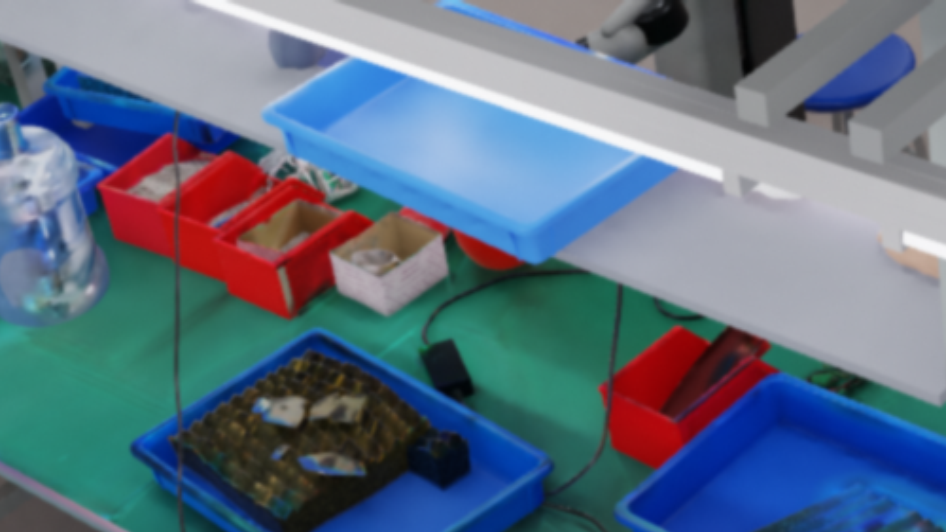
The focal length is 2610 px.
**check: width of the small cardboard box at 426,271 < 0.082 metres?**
no

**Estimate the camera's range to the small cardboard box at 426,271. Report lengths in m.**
4.31 metres

